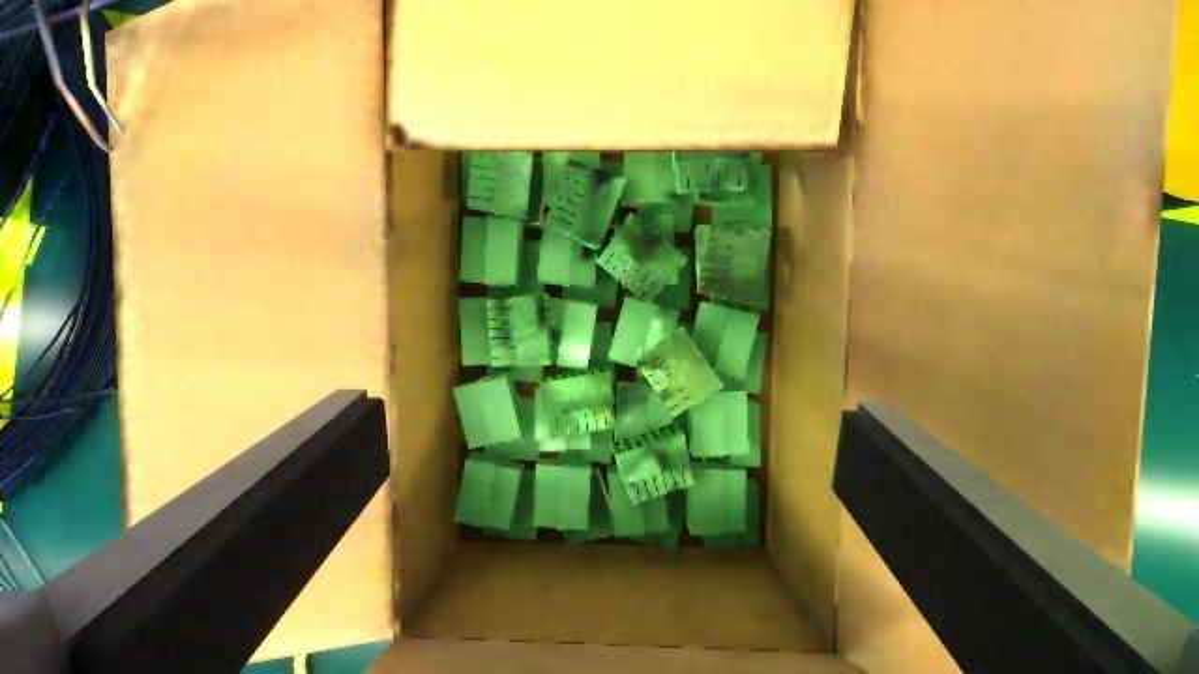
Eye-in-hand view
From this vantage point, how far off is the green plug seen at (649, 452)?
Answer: That's 19.9 centimeters.
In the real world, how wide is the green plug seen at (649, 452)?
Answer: Looks like 2.6 centimeters.
